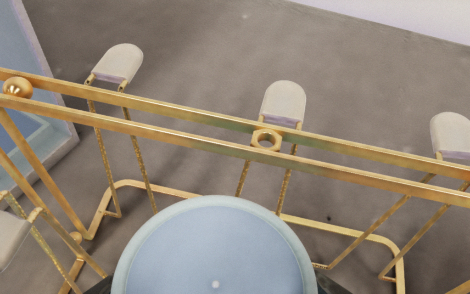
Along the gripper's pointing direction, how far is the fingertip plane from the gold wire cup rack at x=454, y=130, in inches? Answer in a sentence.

The approach-axis offset between the TCP and the gold wire cup rack at x=454, y=130 is 1.8 in.

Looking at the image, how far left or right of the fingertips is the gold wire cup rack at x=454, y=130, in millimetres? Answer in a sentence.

With respect to the gripper tips, the lateral displacement of the gold wire cup rack at x=454, y=130 is 109 mm to the right.

